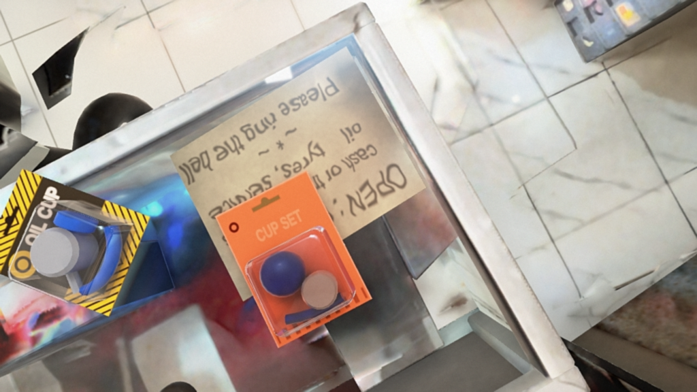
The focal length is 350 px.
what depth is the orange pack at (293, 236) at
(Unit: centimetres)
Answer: About 29.4 centimetres.
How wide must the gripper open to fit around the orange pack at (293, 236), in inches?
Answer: I'd put it at 3.2 inches.
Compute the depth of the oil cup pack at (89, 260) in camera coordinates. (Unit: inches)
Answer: 10.4 inches from the camera.
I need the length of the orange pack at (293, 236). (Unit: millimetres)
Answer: Roughly 120 millimetres at its longest.
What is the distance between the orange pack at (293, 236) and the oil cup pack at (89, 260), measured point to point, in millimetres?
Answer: Straight line: 151 millimetres.
